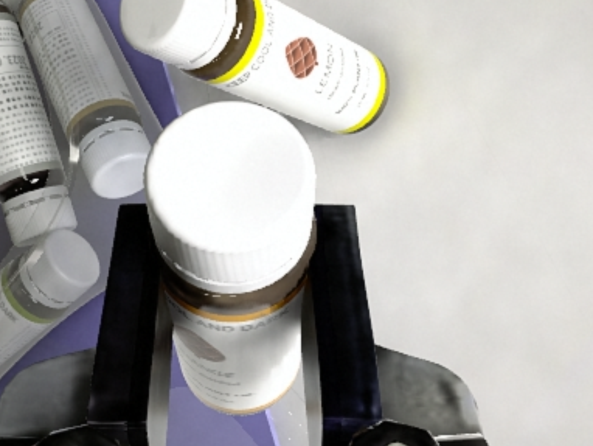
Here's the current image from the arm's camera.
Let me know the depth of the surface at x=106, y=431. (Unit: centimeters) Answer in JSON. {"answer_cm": 10.1}
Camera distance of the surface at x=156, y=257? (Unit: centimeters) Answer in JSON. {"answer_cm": 11.8}
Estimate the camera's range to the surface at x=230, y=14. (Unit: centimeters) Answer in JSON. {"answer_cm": 17.8}
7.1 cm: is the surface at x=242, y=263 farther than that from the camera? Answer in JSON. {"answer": true}
